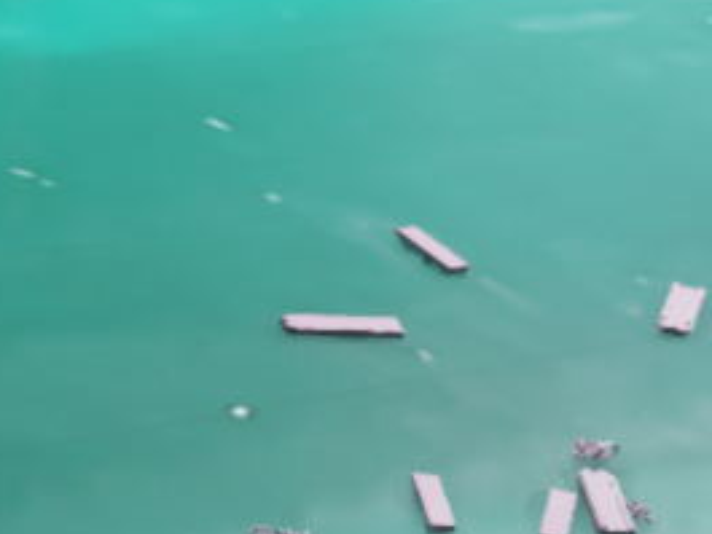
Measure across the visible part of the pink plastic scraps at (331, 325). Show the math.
Physical size ~ 3.2 cm
Endpoints: (279, 323), (402, 328)
Apparent size = sqrt((402 - 279)**2 + (328 - 323)**2) = 123 px
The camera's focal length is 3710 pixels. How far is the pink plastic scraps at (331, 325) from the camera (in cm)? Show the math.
Distance = focal length * physical size / apparent size = 3710 * 3.2 / 123 = 96.5 cm
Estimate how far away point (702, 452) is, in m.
0.918
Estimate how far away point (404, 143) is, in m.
1.089
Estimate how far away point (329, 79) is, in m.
1.132
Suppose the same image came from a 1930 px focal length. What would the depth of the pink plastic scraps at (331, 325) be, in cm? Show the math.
Distance = focal length * physical size / apparent size = 1930 * 3.2 / 123 = 50.2 cm
